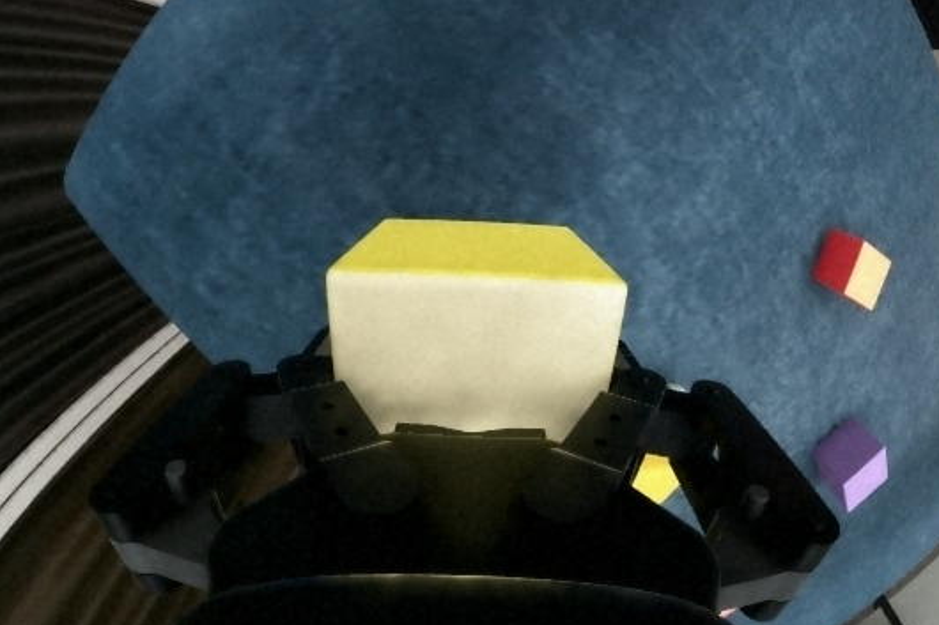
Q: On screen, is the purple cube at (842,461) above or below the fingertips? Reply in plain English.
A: In the photo, the purple cube at (842,461) is below the fingertips.
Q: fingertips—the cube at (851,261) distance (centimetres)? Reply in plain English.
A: Around 24.7 cm to the cube at (851,261).
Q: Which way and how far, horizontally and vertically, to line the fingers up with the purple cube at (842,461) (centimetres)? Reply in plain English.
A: Translate 30.8 cm to the right and 13.6 cm down.
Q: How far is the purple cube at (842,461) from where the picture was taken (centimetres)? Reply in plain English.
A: Roughly 25.2 cm from the viewpoint.
